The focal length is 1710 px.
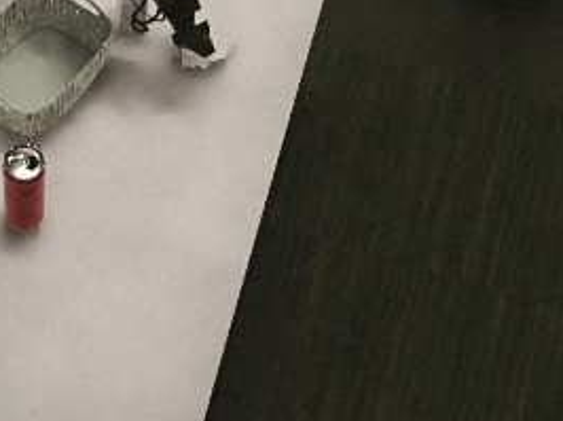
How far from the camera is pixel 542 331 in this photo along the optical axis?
10.675 ft

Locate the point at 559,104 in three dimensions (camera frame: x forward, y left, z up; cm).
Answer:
(351.4, -57.0, 21.7)

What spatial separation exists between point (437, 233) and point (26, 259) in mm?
1168

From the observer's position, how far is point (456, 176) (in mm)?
3397

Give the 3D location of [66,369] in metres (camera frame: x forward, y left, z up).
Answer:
(2.288, 0.287, -0.212)

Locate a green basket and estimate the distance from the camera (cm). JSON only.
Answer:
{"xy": [28, 66], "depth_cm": 251.0}

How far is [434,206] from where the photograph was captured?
3358 millimetres

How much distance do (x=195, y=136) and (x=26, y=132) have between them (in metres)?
0.25

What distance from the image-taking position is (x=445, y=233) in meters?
3.33

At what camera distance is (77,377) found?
2284 mm

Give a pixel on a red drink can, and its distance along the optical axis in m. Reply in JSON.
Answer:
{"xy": [15, 166], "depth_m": 2.263}

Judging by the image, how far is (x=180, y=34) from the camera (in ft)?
7.79

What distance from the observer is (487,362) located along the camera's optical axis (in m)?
3.21

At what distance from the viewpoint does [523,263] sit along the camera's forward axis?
3320 mm
